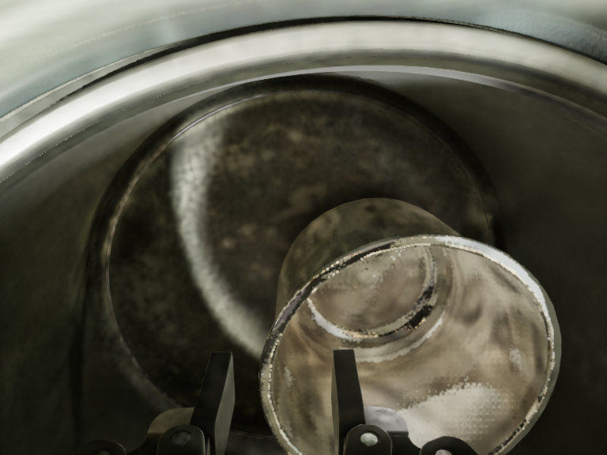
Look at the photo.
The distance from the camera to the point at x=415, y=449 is 13 centimeters.
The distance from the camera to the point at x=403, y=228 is 17 centimeters.
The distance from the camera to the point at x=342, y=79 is 21 centimeters.
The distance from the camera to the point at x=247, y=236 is 23 centimeters.
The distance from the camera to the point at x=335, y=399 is 16 centimeters.
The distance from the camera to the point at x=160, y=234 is 23 centimeters.
